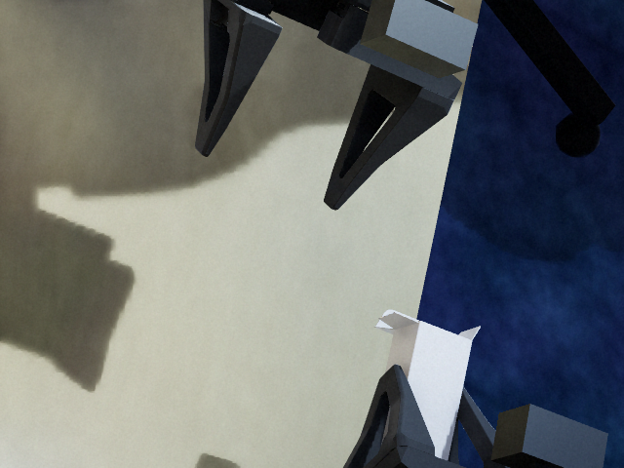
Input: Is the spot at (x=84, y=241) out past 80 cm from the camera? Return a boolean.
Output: True
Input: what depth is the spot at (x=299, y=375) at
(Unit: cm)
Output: 136
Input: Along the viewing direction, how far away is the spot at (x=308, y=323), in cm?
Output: 138
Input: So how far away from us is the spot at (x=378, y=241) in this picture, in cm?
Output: 143
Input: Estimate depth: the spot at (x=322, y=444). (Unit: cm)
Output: 135
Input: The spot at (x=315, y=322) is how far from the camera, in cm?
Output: 138
